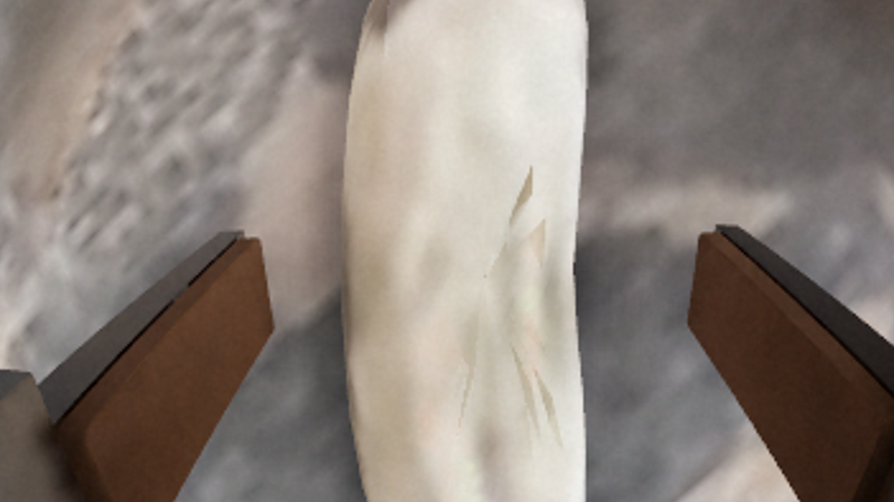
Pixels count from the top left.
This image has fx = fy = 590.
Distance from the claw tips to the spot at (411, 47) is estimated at 3.5 centimeters.
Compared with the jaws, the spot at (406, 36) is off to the left.
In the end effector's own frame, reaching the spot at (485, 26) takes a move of 0.1 centimeters right, 3.5 centimeters up and 1.0 centimeters forward.
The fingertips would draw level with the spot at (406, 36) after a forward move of 1.1 centimeters.
